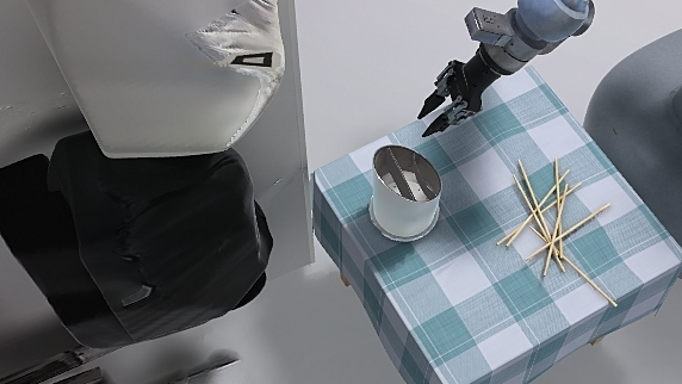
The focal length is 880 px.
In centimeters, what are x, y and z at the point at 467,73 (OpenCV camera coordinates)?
(19.0, -17.7, 133.2)

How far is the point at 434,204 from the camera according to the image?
4.735 ft

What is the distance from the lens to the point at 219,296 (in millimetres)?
1507

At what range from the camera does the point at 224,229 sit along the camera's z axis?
4.481ft

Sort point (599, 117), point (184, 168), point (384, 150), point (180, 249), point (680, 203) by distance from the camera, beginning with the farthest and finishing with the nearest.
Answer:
point (599, 117), point (680, 203), point (384, 150), point (180, 249), point (184, 168)

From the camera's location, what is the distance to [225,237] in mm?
1380

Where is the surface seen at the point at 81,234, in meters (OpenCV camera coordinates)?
(-0.365, 0.060, 1.254)

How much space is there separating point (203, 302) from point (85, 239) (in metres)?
0.289

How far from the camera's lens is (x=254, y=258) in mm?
1485

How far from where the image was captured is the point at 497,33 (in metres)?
1.242

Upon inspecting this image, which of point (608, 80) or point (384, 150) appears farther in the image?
point (608, 80)

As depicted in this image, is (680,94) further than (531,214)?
Yes

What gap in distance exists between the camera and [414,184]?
155.8cm

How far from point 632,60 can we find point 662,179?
309 millimetres

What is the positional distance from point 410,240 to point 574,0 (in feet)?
1.662

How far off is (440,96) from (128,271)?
1.820 ft

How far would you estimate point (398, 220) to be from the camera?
145.6 cm
